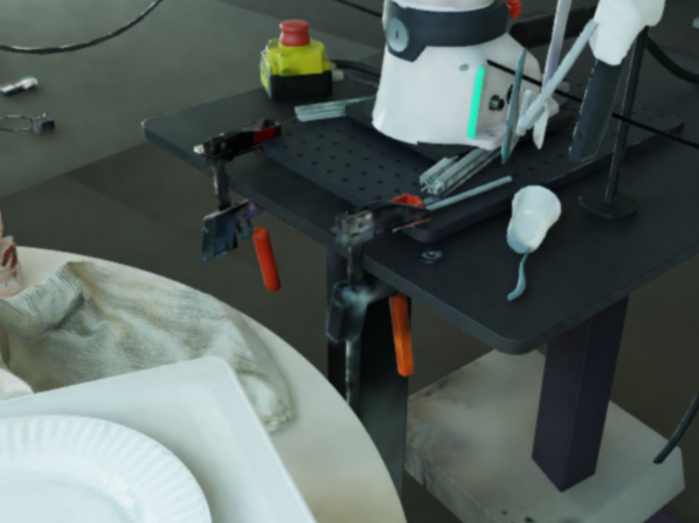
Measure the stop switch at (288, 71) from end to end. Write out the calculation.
Actual size ≈ 9.4 cm
Edge pixels: (264, 88), (324, 46)
Size in the image = √((324 − 264)² + (88 − 46)²) = 73 px
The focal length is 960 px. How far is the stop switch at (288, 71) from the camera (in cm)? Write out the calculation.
Distance = focal length × actual size / size in the image = 960 × 9.4 / 73 = 123.6 cm
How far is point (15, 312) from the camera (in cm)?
88.7
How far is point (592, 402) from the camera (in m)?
1.450
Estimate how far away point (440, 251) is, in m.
0.894
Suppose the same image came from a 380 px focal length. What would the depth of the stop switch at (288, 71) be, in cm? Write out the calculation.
Distance = focal length × actual size / size in the image = 380 × 9.4 / 73 = 48.9 cm
